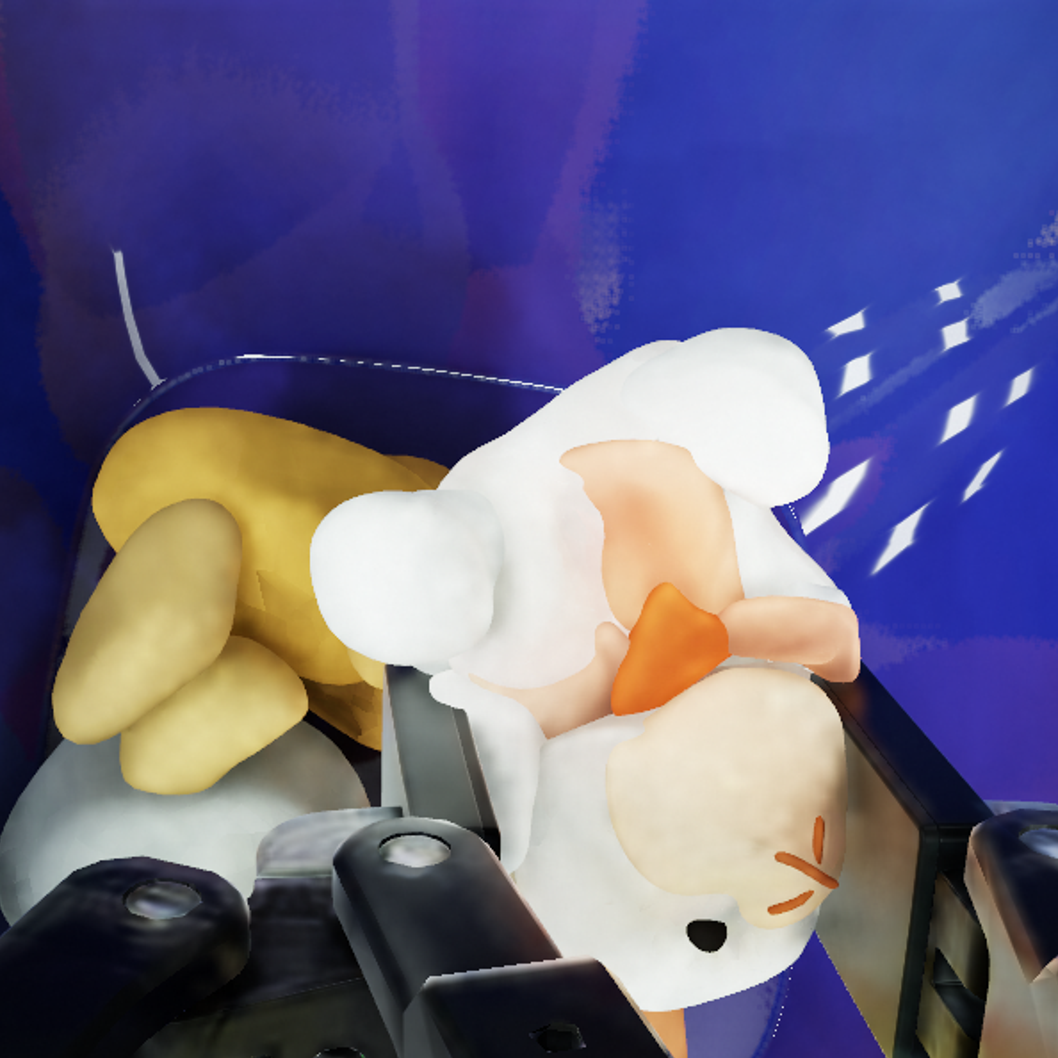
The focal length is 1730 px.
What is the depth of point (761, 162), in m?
0.22
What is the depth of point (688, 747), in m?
0.14
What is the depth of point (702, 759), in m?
0.14
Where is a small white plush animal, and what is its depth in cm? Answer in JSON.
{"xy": [651, 513], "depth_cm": 15.6}
